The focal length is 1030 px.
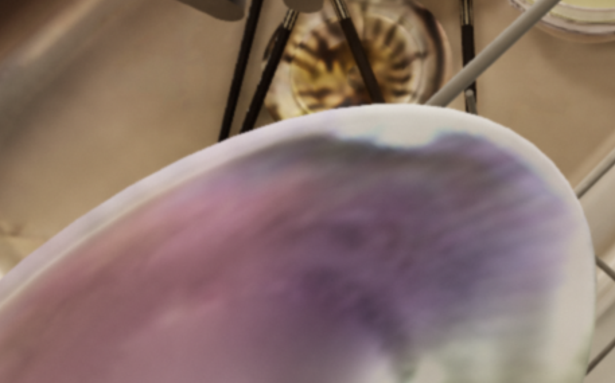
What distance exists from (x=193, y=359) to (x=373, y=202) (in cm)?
5.0

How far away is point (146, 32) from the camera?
0.663 meters

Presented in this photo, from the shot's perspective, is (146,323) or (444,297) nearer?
(146,323)

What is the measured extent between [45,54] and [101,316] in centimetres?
50.3

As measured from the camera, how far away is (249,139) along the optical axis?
0.162 metres

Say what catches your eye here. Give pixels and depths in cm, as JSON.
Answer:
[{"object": "dark chopstick", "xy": [253, 22], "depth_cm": 64.4}, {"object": "bowl", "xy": [610, 24], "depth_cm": 53.9}]

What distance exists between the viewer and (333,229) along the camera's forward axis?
8.36 inches

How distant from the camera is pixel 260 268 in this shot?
0.212 metres

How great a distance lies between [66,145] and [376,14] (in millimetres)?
209

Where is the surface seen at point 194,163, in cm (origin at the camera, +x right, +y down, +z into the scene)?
(-1.7, -0.4, 15.8)

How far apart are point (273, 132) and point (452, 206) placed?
0.214ft

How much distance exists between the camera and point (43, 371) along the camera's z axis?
18.9 cm

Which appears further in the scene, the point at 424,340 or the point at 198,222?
the point at 424,340

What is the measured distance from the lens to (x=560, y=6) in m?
0.532

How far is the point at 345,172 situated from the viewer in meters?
0.193

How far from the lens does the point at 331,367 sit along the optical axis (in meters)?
0.241

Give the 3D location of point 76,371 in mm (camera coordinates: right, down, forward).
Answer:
(-44, 34, 197)

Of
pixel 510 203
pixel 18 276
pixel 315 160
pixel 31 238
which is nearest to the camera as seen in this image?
pixel 18 276
